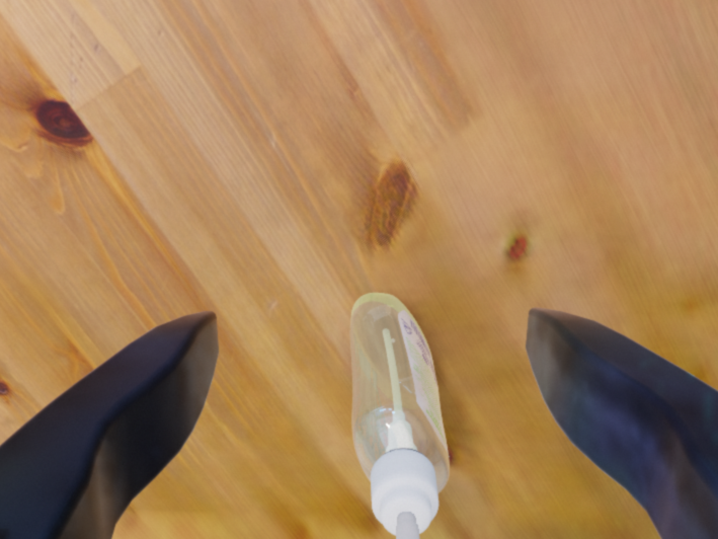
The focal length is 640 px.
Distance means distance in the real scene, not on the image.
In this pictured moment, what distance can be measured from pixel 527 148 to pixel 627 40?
0.07 metres

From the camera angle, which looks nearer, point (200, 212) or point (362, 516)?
point (200, 212)

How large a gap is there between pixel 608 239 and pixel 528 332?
0.22 m

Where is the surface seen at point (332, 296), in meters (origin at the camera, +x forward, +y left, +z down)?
(0.385, 0.016, 0.016)

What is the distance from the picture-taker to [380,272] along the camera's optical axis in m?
0.38

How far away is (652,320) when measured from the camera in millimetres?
387

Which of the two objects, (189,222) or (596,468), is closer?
(189,222)

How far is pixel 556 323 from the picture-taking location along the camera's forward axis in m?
0.15

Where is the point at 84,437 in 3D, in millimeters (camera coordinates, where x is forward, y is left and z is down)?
(108, 46, 28)

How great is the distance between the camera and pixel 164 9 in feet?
1.08

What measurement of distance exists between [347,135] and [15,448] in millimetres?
272

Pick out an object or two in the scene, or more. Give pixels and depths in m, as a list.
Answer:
- clear pump bottle [402,370]: 0.305 m

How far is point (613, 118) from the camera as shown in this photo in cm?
34.6

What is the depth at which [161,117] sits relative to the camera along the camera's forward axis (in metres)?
0.35

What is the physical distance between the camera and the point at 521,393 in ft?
1.33

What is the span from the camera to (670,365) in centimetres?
12.8

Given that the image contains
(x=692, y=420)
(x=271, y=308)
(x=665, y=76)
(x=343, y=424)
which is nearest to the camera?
(x=692, y=420)

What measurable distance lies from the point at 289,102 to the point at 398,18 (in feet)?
0.24
